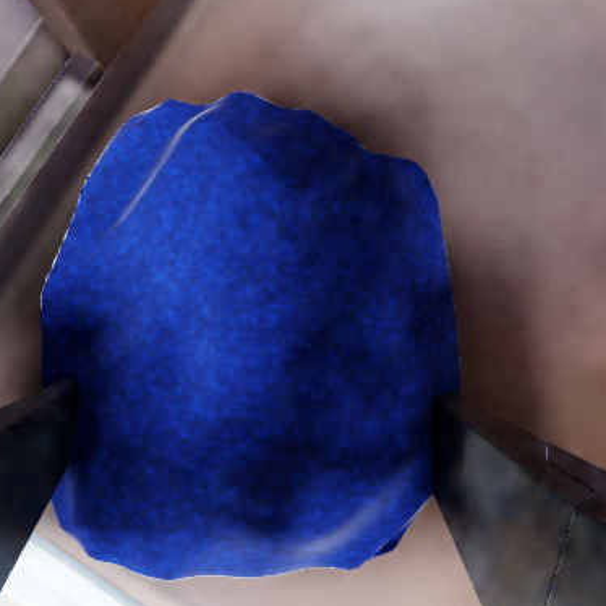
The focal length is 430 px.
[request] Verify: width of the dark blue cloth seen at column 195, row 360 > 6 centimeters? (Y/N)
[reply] Y
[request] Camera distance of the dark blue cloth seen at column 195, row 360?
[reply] Approximately 9.3 centimeters
